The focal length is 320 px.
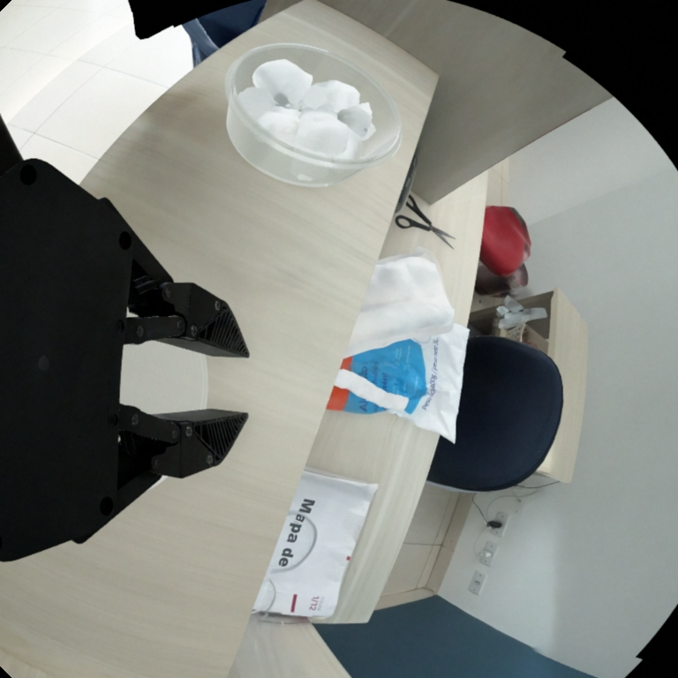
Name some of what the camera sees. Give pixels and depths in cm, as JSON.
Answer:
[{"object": "white cotton strip", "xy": [357, 388], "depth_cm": 49.2}]

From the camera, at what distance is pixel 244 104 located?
19.3 centimetres

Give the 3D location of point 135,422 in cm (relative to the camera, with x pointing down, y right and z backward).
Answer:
(2.8, -6.7, -9.1)

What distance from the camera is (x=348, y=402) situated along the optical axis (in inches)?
19.86

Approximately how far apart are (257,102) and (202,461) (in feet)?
0.802

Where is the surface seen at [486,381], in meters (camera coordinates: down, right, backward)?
(0.106, 0.365, -0.741)

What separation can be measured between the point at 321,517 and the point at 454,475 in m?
0.309

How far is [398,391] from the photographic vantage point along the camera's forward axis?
1.791 ft

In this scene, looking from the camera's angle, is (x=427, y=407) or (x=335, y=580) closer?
(x=335, y=580)

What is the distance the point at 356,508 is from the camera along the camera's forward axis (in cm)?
46.1

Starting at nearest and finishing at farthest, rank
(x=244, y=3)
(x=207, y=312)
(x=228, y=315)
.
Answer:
(x=207, y=312), (x=228, y=315), (x=244, y=3)

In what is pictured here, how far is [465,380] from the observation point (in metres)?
0.777

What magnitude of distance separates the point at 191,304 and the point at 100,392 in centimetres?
7.1

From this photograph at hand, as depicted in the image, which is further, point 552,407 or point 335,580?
point 552,407

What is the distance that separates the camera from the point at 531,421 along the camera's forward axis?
1.981ft

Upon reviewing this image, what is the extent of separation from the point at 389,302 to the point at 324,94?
13.81 inches

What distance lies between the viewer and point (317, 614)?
39.5cm

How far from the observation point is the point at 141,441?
0.112m
